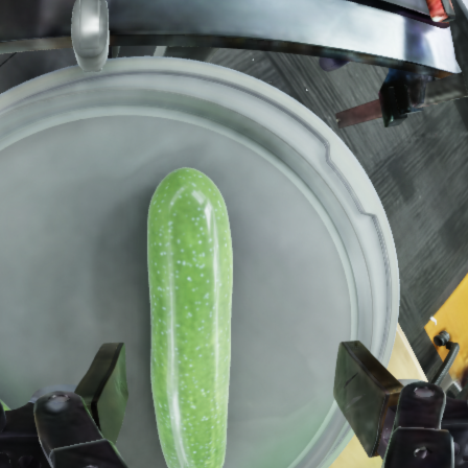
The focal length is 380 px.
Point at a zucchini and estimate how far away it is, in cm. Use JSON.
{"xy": [194, 247], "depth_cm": 16.6}
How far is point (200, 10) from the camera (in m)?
0.198
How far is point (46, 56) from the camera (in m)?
0.865
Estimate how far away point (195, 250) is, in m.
0.166
